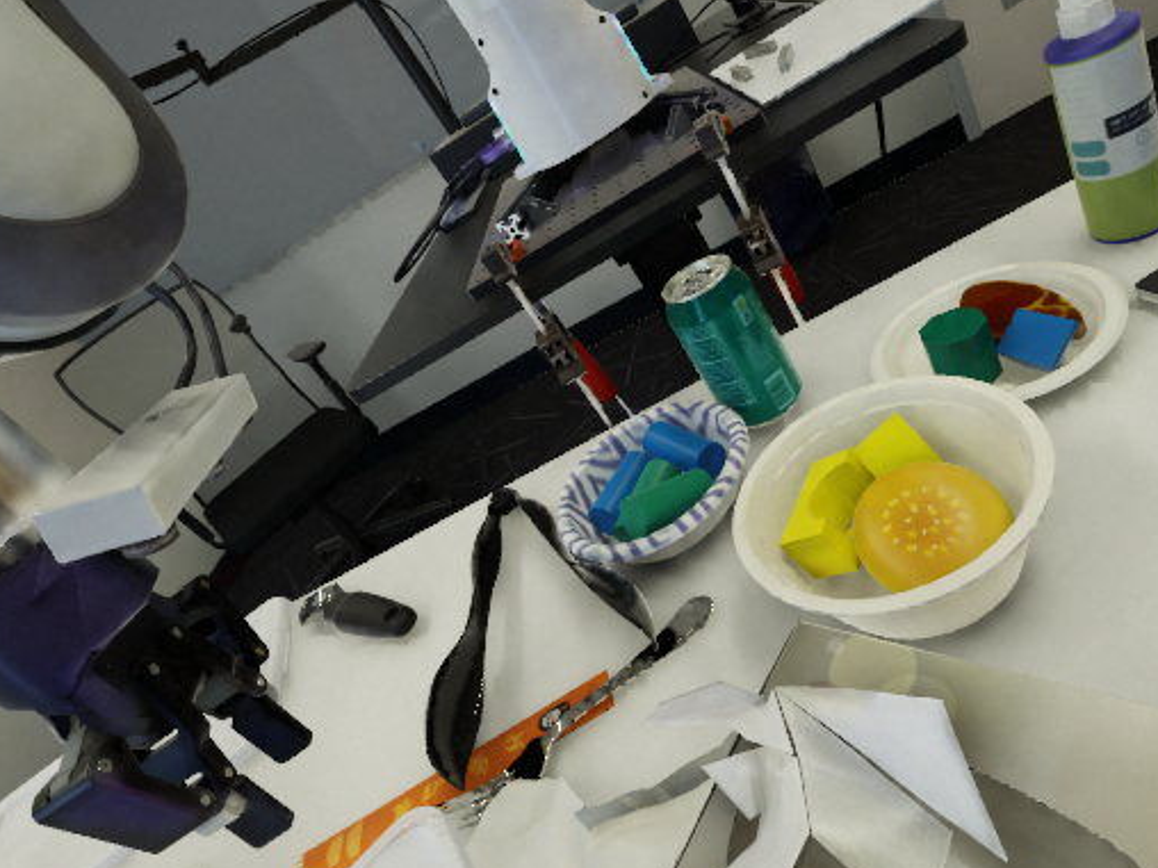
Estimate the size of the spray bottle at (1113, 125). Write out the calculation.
Physical size ≈ 15.3 cm
Edge pixels: (1084, 7), (1142, 239)
Size in pixels = √((1142 - 1084)² + (239 - 7)²) = 239 px
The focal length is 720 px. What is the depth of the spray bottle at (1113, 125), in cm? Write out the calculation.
Distance from the camera = focal length × physical size / size in pixels = 720 × 15.3 / 239 = 46.1 cm
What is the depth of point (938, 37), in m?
0.55
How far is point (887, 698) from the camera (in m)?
0.17
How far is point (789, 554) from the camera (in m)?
0.38
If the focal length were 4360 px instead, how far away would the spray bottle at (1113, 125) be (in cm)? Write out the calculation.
Distance from the camera = focal length × physical size / size in pixels = 4360 × 15.3 / 239 = 279.1 cm
